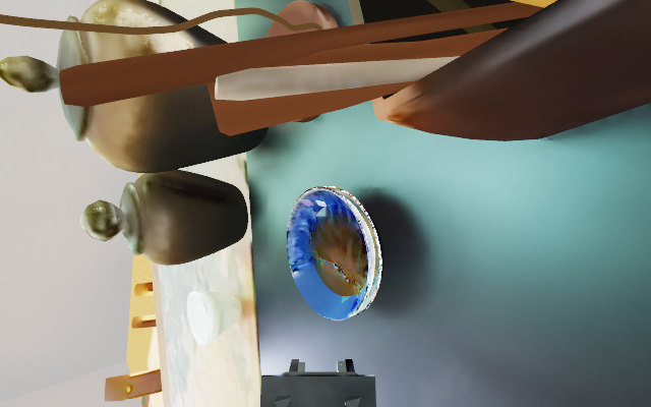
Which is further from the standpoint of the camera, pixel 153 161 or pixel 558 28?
pixel 153 161

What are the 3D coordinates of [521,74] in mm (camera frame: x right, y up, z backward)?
(45, 29, -85)

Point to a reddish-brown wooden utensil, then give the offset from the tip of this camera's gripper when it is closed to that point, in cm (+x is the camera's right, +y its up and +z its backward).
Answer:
[81,81], offset (-4.1, 10.4, 11.8)

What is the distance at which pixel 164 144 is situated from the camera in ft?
0.871

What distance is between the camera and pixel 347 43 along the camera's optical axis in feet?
0.297

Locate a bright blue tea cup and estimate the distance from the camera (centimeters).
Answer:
(321,258), 26.0 centimeters

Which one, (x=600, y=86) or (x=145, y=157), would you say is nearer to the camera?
(x=600, y=86)

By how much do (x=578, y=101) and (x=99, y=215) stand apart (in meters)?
0.325

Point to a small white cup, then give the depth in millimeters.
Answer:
(201, 335), 394 millimeters

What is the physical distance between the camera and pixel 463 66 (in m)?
0.082

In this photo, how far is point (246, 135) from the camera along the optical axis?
31.6cm

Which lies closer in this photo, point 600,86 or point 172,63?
point 172,63

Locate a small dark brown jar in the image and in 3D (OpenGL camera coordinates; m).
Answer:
(203, 225), at (-0.107, -0.019, -0.330)

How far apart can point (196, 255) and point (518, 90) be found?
310mm

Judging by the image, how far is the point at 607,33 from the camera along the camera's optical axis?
73 mm

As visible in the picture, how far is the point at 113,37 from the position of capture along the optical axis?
0.237m

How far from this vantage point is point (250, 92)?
0.255 feet

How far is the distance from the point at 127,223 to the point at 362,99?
0.289 metres

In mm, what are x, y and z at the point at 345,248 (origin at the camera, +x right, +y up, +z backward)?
(13, -29, -240)

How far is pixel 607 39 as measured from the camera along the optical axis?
7.5 centimetres

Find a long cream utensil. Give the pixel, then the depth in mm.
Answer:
(257, 83), 74 mm

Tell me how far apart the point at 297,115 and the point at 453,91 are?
3.7 centimetres
